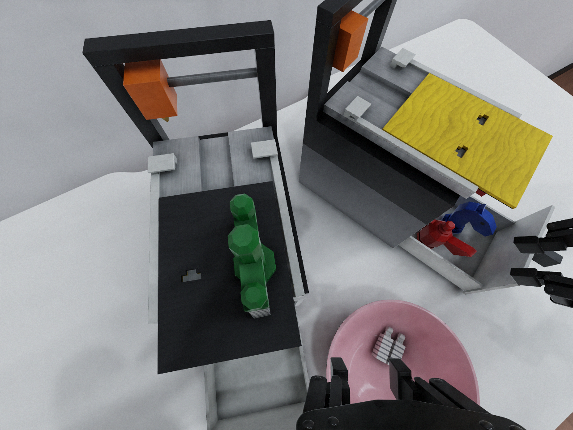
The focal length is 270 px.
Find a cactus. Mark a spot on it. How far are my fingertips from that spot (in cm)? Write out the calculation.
Where the fingertips would meet: pixel (366, 373), depth ≈ 17.0 cm
Cactus: pixel (248, 262), depth ≈ 15.5 cm
Forward = object depth - fingertip depth = 15.5 - 17.0 = -1.5 cm
Right of the fingertips ≈ -7.3 cm
Down from the fingertips ≈ -7.4 cm
Total distance = √(forward² + right² + down²) = √((-1.5)² + (-7.3)² + (-7.4)²) = 10.5 cm
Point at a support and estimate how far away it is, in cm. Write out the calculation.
Position in the image: (380, 348)
Opposite edges: (378, 359), (391, 328)
Size in pixels = √((391 - 378)² + (359 - 328)²) = 34 px
True size ≈ 4.0 cm
Distance = focal length × true size / size in pixels = 270 × 4.0 / 34 = 31.8 cm
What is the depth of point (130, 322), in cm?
34.5
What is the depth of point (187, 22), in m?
0.313
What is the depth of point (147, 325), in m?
0.344
